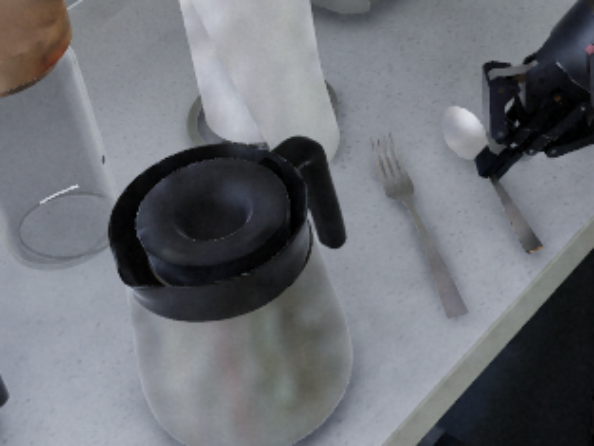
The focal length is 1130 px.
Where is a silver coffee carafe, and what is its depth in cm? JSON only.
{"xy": [228, 393], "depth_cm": 73.4}
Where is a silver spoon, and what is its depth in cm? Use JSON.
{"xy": [458, 137], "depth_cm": 96.5}
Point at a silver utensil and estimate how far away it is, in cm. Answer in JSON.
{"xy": [445, 281], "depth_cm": 87.0}
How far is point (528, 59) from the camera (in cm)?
84.3
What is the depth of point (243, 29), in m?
0.900
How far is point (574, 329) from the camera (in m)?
1.019
